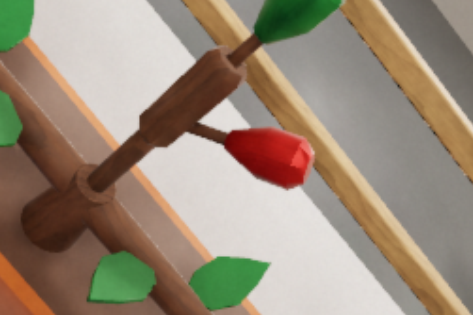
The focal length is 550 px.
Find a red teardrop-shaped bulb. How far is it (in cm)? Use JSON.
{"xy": [285, 157], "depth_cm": 15.2}
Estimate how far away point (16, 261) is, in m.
0.20
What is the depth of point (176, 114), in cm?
16.0
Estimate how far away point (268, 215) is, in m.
0.40
